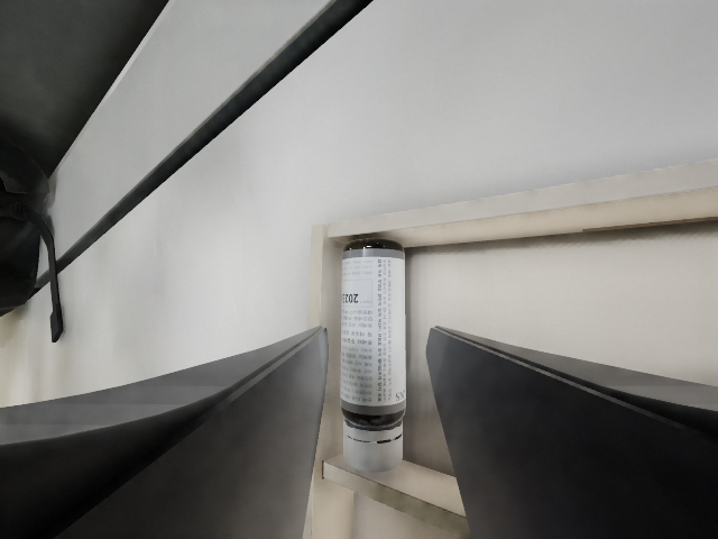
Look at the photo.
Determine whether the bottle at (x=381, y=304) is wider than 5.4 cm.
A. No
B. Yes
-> A. No
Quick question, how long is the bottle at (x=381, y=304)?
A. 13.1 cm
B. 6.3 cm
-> B. 6.3 cm
